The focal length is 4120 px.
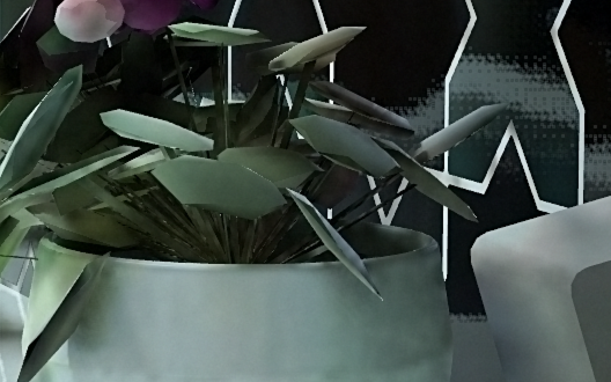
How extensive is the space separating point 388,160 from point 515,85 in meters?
0.132

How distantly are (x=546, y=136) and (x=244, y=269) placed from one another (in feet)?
0.511

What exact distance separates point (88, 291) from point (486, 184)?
203mm

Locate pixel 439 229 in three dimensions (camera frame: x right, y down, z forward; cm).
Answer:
(4.3, 1.2, 131.6)

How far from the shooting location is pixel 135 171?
3.754ft

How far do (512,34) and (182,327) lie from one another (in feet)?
0.634

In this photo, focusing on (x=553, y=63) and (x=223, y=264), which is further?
(x=553, y=63)

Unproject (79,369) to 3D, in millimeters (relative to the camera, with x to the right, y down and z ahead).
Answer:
(-62, 49, 1122)

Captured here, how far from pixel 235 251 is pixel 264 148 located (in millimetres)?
30

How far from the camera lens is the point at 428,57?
132.0 centimetres

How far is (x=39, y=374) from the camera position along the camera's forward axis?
44.85 inches

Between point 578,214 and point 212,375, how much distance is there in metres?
0.218

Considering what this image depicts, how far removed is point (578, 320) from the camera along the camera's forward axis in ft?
2.934

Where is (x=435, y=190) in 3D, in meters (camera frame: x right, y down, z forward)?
(0.036, 0.000, 1.139)

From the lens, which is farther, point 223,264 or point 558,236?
point 223,264

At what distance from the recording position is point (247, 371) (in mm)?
1106

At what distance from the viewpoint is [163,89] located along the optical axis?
1.170 metres

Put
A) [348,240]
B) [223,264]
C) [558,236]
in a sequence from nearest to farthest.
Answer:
[558,236]
[223,264]
[348,240]

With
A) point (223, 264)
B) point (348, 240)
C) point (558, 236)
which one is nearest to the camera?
point (558, 236)

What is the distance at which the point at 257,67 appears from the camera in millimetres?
1159

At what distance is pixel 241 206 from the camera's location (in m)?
1.103

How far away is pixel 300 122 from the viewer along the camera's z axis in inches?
44.17

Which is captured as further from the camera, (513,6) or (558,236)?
(513,6)
